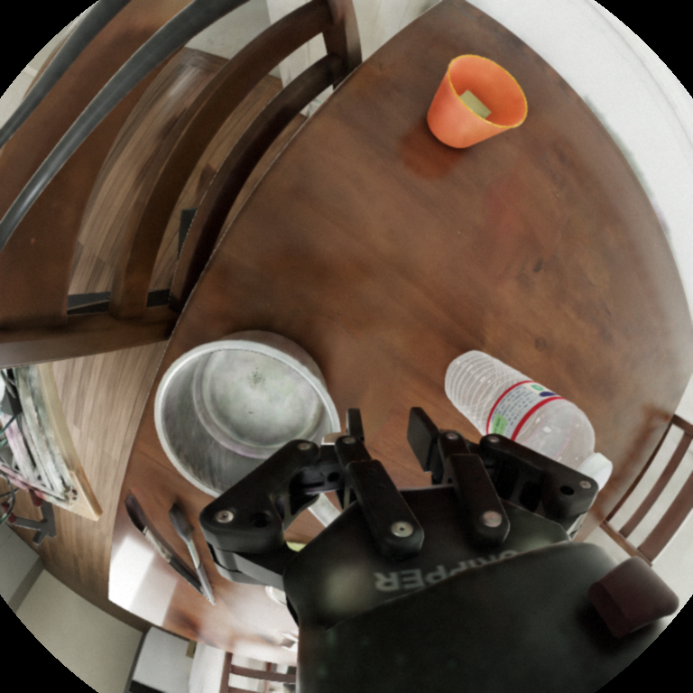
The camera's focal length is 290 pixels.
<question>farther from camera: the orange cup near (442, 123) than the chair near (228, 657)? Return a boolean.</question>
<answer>false</answer>
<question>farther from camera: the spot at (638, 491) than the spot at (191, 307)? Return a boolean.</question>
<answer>true</answer>
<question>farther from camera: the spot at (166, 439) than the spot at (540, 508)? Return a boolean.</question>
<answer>true</answer>
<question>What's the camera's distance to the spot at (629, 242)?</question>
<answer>27.8 cm</answer>
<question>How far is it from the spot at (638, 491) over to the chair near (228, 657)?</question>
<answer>168.8 cm</answer>
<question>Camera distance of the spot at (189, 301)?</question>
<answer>25.7 cm</answer>
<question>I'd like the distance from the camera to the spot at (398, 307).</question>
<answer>27.6 cm</answer>
